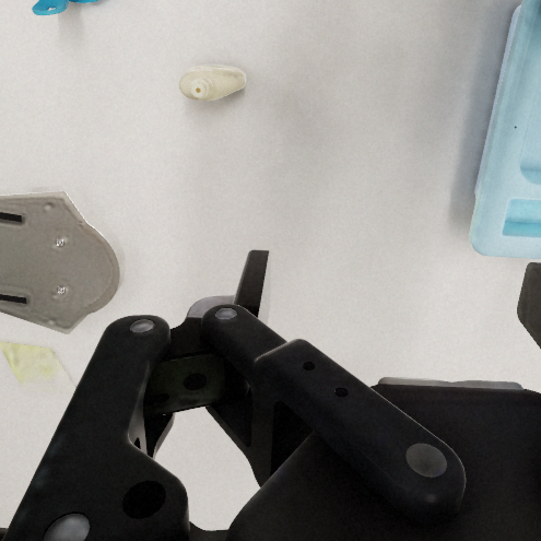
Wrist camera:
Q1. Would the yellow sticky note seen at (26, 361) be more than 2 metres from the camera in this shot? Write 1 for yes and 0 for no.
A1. 0

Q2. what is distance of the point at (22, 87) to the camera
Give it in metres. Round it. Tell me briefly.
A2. Roughly 0.51 metres.

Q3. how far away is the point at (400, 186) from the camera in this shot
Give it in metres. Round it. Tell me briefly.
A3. Looks like 0.53 metres.

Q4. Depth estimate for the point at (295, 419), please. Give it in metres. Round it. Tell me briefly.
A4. I'd say 0.10 metres.

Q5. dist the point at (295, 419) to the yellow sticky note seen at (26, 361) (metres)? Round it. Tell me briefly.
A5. I get 0.69 metres.

